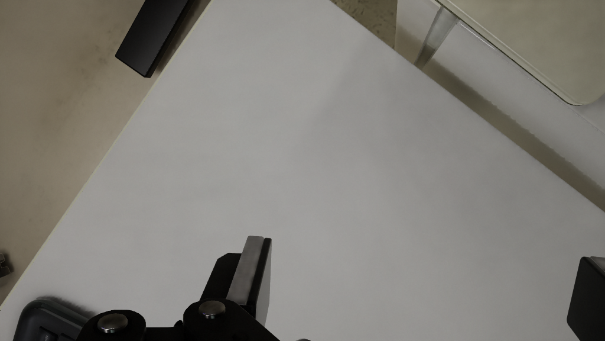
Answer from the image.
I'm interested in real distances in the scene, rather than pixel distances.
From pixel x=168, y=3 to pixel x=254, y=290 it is 1043 mm.
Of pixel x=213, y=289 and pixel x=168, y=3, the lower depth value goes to pixel x=213, y=289.
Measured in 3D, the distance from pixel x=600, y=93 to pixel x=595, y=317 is 133 mm.
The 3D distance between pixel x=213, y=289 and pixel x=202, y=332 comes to 26 mm.
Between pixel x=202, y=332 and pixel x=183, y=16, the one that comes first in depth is pixel x=202, y=332.
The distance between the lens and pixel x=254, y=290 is 122 mm.
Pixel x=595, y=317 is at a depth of 139 mm.
